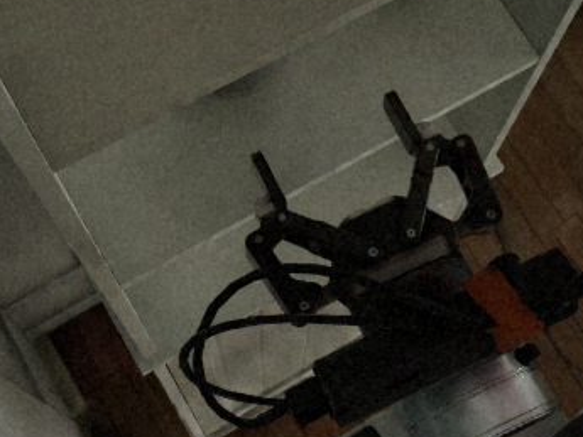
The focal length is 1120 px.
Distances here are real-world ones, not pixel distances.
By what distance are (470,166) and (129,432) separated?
1.257 m

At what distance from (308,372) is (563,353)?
0.441 meters

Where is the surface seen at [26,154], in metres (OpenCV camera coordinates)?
(-0.116, -0.028, 0.501)

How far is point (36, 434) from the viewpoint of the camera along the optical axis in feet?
4.383

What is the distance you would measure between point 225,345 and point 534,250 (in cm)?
87.1

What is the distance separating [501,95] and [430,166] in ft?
0.919

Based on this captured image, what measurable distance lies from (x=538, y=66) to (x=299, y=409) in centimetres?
39.9

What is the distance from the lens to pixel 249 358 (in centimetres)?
135.3

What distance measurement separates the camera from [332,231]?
64.9cm

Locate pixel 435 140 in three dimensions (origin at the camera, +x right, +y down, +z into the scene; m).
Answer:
(0.087, -0.047, 0.672)

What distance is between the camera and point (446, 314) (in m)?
0.537

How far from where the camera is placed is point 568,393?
1.834 meters

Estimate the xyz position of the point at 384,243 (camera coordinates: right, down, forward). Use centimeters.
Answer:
(5.5, 1.5, 65.4)

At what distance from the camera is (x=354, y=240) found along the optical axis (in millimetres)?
648

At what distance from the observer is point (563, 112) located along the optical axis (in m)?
1.994

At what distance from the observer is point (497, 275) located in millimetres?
555

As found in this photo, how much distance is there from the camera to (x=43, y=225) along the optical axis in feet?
4.886
